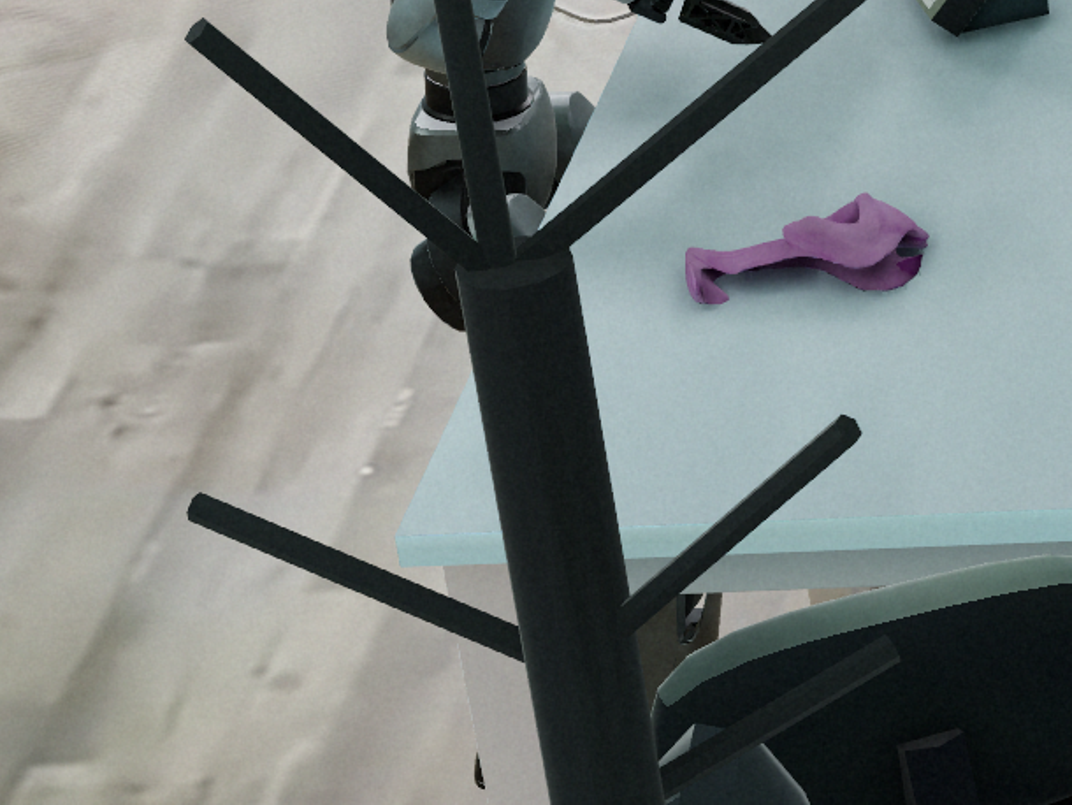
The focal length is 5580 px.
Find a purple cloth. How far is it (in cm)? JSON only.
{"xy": [809, 245], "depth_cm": 431.1}
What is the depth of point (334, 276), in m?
6.260
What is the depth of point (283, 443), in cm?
589.8
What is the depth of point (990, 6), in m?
4.704
